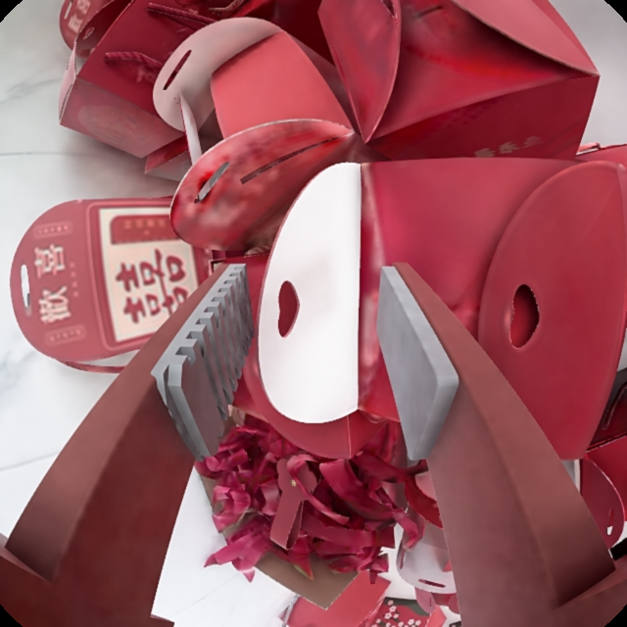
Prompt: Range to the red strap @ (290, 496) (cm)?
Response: 19.7 cm.

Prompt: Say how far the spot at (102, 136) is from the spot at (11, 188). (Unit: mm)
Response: 91 mm.

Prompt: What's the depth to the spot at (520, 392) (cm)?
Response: 6.6 cm.

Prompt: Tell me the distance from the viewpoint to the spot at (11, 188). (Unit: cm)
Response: 13.1 cm.

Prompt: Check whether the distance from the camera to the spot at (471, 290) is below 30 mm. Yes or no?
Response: No.

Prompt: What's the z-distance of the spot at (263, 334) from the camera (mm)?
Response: 65 mm.

